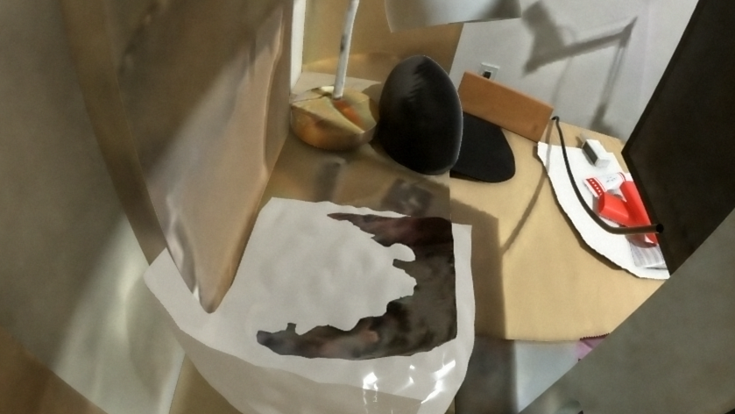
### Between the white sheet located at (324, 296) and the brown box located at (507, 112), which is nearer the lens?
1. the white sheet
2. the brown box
1

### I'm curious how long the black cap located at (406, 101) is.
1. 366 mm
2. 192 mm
2

